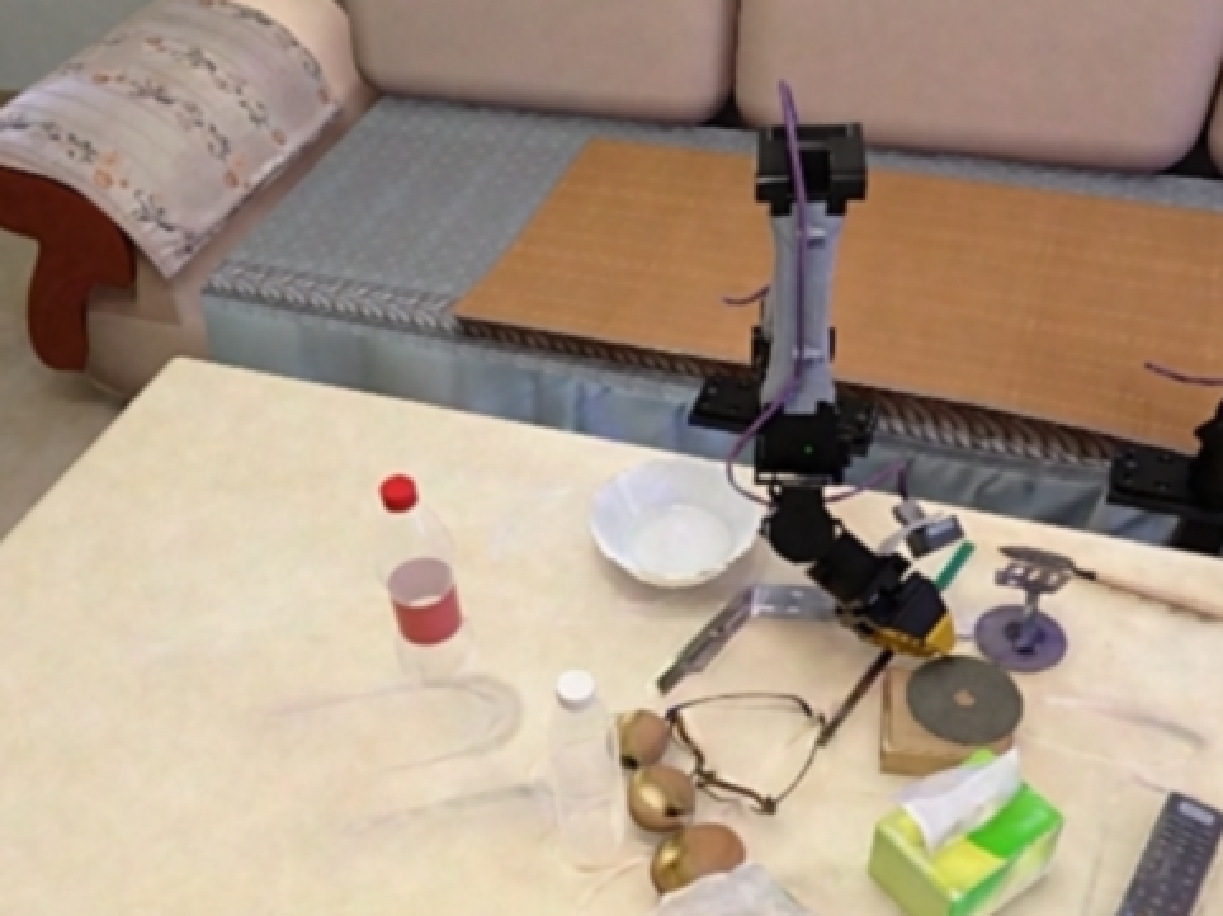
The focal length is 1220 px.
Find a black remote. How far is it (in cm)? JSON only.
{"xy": [1170, 902], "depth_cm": 95.8}
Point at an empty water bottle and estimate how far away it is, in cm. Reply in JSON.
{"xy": [595, 830], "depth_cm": 101.3}
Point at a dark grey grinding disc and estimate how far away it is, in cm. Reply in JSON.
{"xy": [973, 719], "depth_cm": 106.6}
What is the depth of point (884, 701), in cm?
110.4
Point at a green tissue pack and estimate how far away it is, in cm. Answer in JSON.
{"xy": [937, 858], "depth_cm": 93.1}
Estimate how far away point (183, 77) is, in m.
2.004
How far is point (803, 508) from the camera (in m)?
1.029
